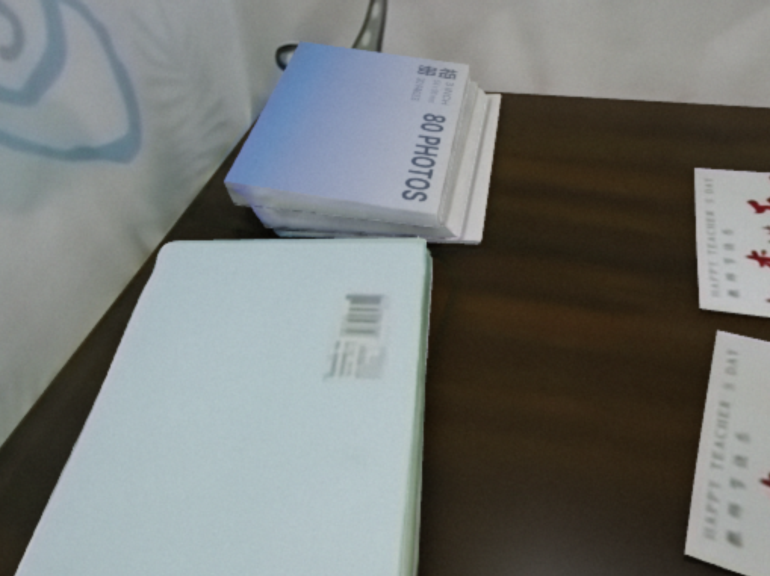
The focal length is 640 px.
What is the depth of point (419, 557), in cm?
24.7
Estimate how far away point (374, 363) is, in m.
0.293
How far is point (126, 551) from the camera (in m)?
0.247
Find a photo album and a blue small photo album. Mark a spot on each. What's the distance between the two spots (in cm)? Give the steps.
Photo album: pixel (472, 136), depth ≈ 41.4 cm
Blue small photo album: pixel (353, 148), depth ≈ 38.0 cm
Gap across the image ≈ 7.6 cm
Depth gap = 41.4 - 38.0 = 3.4 cm
Distance = sqrt(gap across the image^2 + depth gap^2) = sqrt(7.6^2 + 3.4^2) = 8.3 cm
